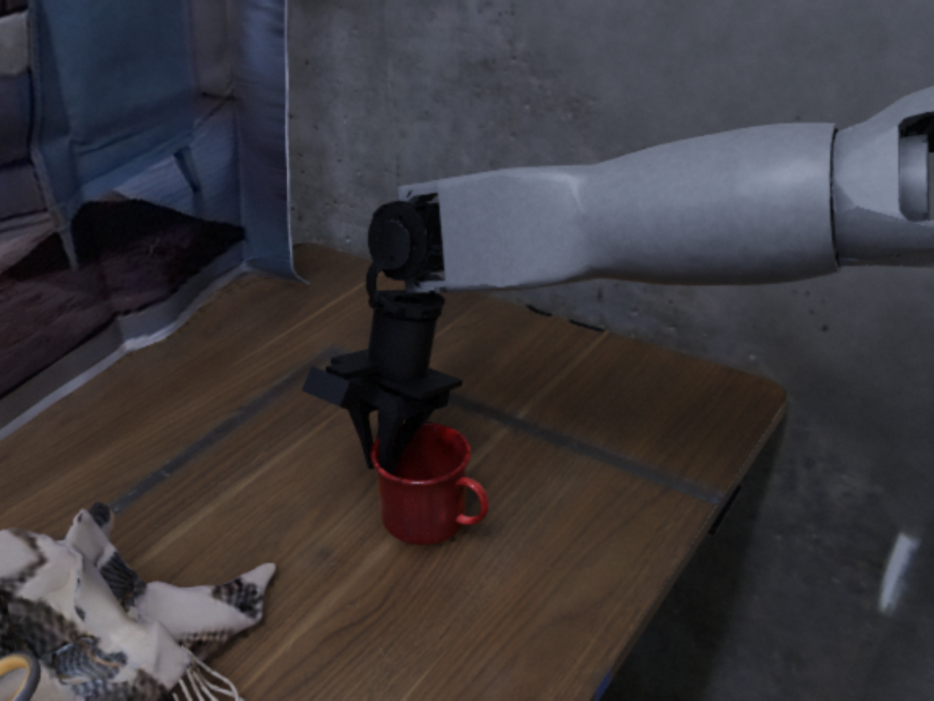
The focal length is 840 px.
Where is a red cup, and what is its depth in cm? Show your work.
Location: (438, 450)
Opposite edges: (379, 499), (466, 472)
Span in pixels = sqrt((466 - 379)^2 + (499 - 472)^2) = 91 px
Real span: about 8.3 cm
Depth = focal length * real span / span in pixels = 840 * 8.3 / 91 = 76.6 cm
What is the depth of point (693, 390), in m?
0.938
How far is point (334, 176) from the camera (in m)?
1.256
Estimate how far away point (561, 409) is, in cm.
92.8
